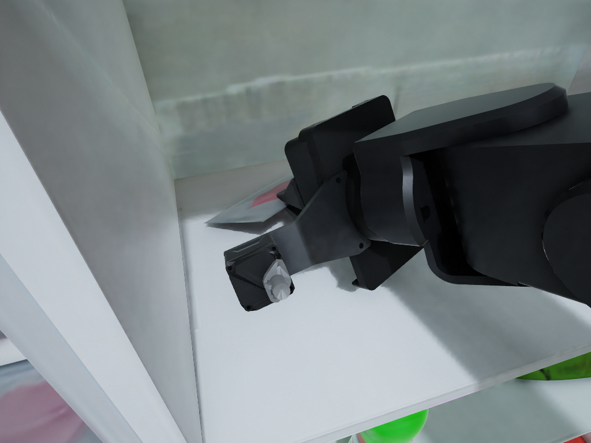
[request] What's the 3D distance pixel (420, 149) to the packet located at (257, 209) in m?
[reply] 0.158
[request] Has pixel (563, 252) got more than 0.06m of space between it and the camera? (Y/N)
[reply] Y
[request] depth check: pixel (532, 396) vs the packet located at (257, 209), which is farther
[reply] pixel (532, 396)
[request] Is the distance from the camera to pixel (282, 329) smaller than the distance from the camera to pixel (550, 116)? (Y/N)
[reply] N
